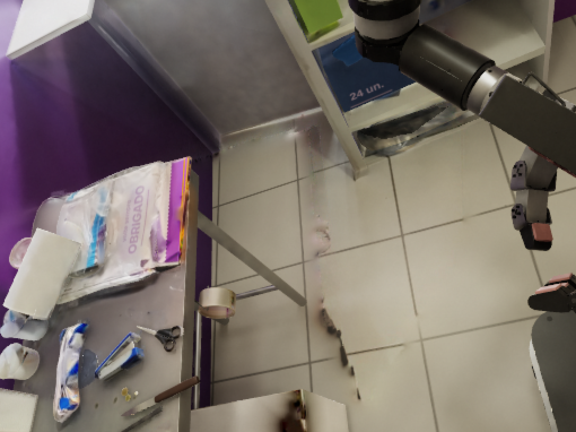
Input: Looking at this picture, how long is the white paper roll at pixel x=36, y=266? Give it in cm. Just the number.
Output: 19.2
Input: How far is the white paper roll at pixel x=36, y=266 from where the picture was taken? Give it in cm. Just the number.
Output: 100.7
